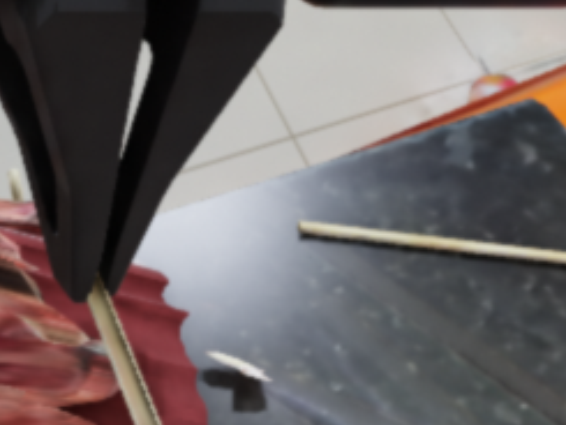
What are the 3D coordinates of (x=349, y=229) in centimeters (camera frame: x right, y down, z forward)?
(2.7, 0.6, 35.2)

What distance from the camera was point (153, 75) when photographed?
0.16 meters

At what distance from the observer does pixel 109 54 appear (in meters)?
0.14

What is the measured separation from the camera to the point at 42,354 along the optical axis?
25.8cm

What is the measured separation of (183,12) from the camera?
5.93 inches

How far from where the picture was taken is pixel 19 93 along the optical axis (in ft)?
0.60

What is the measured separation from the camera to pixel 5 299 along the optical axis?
252mm

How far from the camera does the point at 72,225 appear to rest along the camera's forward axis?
172mm

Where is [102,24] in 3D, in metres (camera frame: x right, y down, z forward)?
(-0.029, -0.030, 0.139)

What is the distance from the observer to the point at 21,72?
0.603 ft

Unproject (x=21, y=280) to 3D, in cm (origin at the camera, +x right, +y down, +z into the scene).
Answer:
(-7.6, 1.9, 25.6)

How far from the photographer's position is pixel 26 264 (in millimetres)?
265
